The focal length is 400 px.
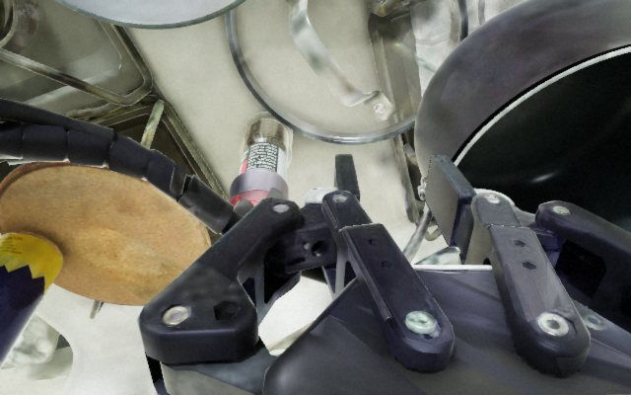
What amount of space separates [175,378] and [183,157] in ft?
1.078

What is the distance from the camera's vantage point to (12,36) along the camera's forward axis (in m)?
0.302

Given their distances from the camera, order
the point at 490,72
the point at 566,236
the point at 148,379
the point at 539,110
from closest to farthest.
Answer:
the point at 566,236
the point at 490,72
the point at 539,110
the point at 148,379

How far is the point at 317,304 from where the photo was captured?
1.523 ft

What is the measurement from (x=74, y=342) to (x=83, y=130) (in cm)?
50.7

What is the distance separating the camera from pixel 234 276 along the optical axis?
90mm

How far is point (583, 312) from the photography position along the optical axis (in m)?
0.086

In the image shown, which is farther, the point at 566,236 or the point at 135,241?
the point at 135,241

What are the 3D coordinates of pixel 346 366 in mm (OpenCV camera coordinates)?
(6, 31, 73)

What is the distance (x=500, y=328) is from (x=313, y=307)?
398mm

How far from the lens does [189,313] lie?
80mm

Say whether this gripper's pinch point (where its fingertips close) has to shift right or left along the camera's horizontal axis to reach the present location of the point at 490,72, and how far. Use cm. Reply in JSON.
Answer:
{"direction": "right", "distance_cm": 5.9}

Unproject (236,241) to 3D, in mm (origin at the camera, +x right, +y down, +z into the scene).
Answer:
(-20, 11, 102)

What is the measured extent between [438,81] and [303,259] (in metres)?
0.167

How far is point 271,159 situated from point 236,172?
0.097 meters

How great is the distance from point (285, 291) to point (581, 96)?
27.0cm

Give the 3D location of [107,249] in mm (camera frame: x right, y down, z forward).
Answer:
(-192, 48, 366)

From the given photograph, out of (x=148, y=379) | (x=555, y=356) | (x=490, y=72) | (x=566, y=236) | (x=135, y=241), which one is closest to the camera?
(x=555, y=356)

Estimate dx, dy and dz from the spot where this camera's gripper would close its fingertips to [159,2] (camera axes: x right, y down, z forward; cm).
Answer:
(-12.8, -11.2, 7.6)

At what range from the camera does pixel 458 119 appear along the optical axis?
21.2 centimetres

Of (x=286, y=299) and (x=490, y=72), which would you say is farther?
(x=286, y=299)

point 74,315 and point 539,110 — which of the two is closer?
point 539,110

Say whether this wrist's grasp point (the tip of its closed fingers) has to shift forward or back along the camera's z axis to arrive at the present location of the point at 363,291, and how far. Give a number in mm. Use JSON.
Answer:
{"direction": "back", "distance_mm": 80}

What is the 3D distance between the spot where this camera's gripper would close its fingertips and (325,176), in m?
0.208

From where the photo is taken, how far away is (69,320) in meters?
0.496

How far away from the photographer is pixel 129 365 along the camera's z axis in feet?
1.608

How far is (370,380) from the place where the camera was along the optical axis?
0.071 metres
